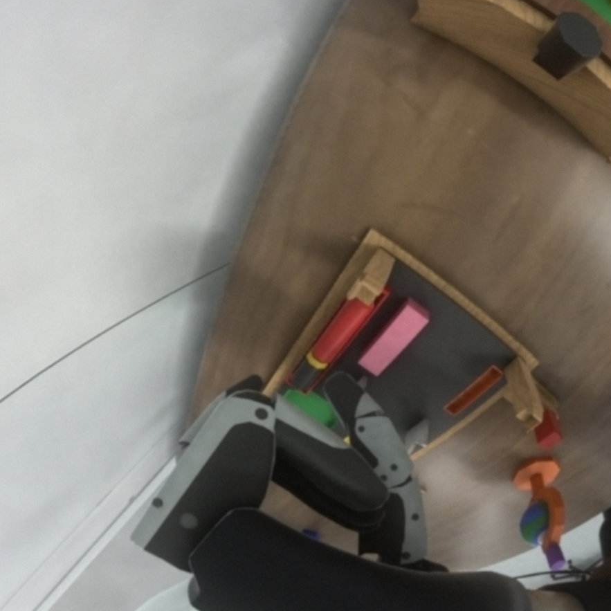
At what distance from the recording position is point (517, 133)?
0.449ft

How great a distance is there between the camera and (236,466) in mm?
62

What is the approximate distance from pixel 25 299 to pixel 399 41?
0.299 m

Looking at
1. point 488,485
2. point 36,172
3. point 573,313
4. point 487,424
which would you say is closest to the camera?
point 36,172

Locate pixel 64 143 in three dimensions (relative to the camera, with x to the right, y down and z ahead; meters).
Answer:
(-0.130, -0.087, 0.109)

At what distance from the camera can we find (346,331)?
0.202 m

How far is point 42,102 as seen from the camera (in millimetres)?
81

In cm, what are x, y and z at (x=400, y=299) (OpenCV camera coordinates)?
(6.6, -0.4, 20.1)

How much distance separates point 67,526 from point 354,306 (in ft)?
1.854

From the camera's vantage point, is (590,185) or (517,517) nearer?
(590,185)

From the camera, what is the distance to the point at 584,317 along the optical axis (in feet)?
0.523

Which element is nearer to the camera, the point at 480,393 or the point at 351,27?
the point at 351,27

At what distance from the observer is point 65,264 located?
16.2 cm

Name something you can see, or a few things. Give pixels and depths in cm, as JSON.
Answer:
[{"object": "stand", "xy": [546, 470], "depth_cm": 20.9}, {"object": "globe", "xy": [538, 525], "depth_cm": 15.7}, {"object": "pen", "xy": [347, 322], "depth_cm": 19.9}]

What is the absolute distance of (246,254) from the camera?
9.86 inches

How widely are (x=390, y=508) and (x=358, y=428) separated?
0.130 feet

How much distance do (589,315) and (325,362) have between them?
21.3cm

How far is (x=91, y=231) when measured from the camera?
0.169 meters
